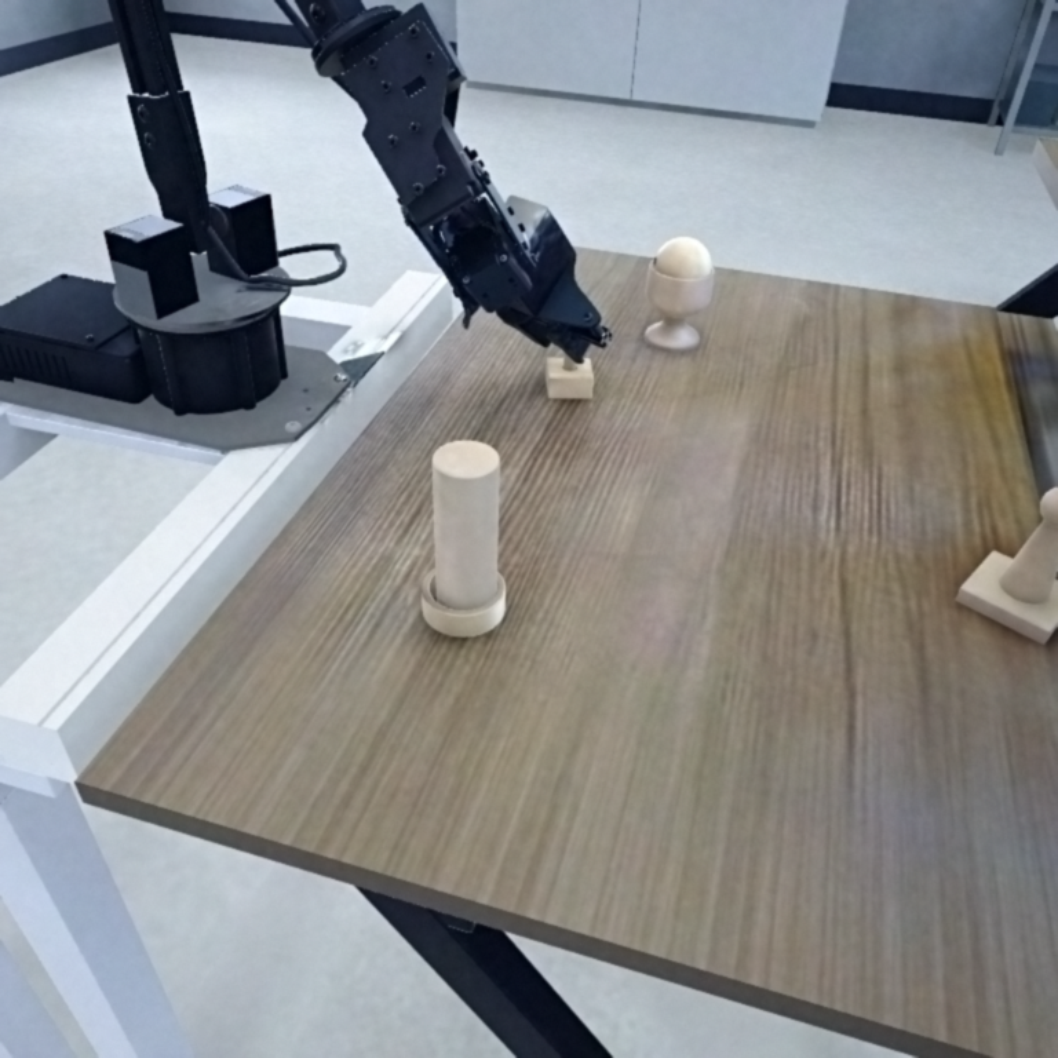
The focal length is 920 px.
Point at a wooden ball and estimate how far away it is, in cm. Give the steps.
Pixel: (689, 262)
Endpoints: (654, 258), (710, 258)
Size in pixels = 710 − 654 = 56 px
Real size ≈ 3.9 cm
Depth = focal length × real size / size in pixels = 920 × 3.9 / 56 = 64.1 cm
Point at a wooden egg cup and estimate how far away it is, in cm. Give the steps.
Pixel: (690, 292)
Endpoints: (648, 303), (702, 311)
Size in pixels = √((702 − 648)² + (311 − 303)²) = 55 px
Real size ≈ 3.9 cm
Depth = focal length × real size / size in pixels = 920 × 3.9 / 55 = 65.2 cm
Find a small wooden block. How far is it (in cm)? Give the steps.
Pixel: (573, 380)
Endpoints: (545, 378), (593, 378)
Size in pixels = 593 − 545 = 48 px
Real size ≈ 3.2 cm
Depth = focal length × real size / size in pixels = 920 × 3.2 / 48 = 61.3 cm
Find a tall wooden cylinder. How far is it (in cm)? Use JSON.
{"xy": [471, 475], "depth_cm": 39.2}
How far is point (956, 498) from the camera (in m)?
0.55
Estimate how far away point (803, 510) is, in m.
0.54
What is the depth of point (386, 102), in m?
0.43
